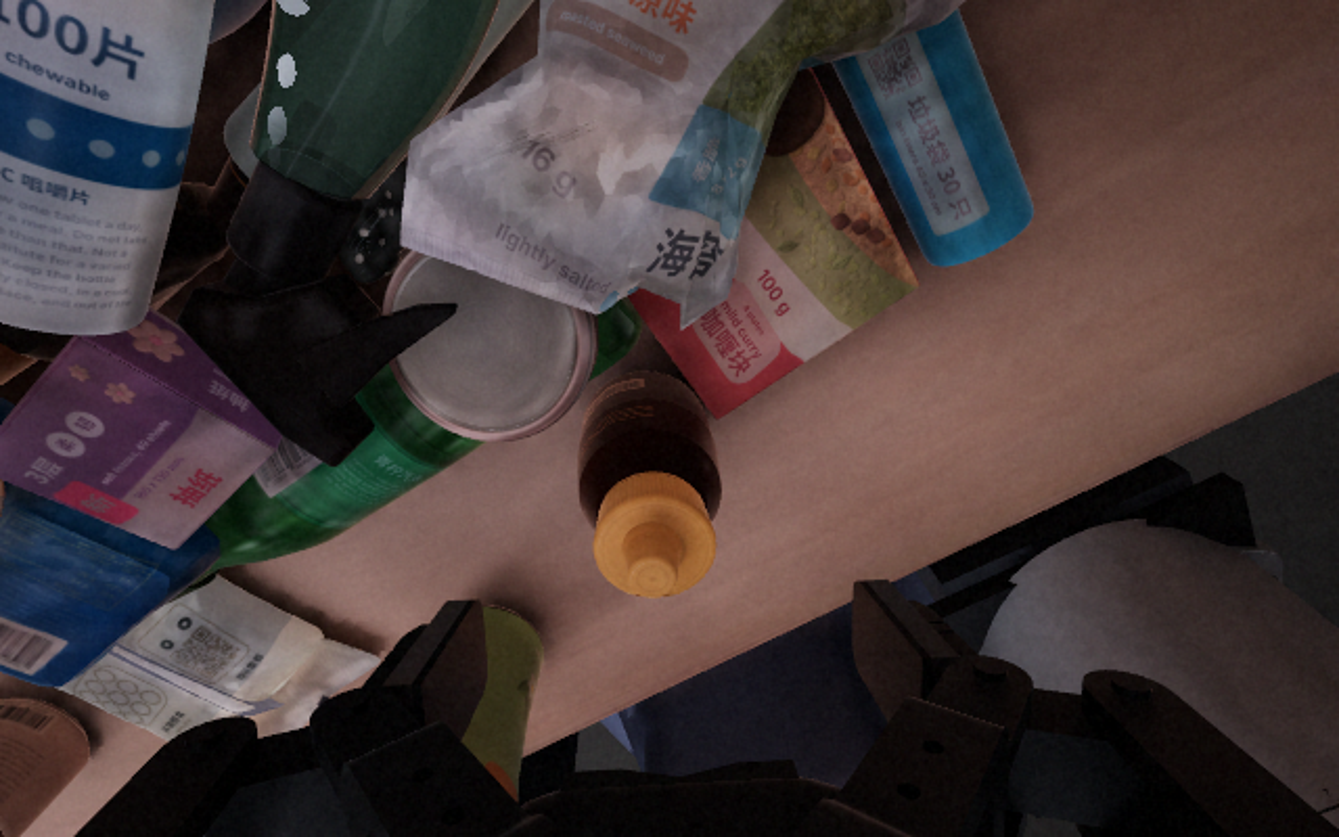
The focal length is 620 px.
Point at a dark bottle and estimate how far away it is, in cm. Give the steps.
Location: (681, 444)
Edges: (577, 454), (715, 442)
Size in pixels = √((715 - 577)² + (454 - 442)²) = 139 px
True size ≈ 5.5 cm
Depth = focal length · true size / size in pixels = 620 · 5.5 / 139 = 24.5 cm
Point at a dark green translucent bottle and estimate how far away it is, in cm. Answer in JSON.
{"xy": [321, 147], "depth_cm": 17.4}
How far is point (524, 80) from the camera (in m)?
0.184
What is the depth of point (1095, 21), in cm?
24.2
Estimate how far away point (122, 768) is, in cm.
38.8
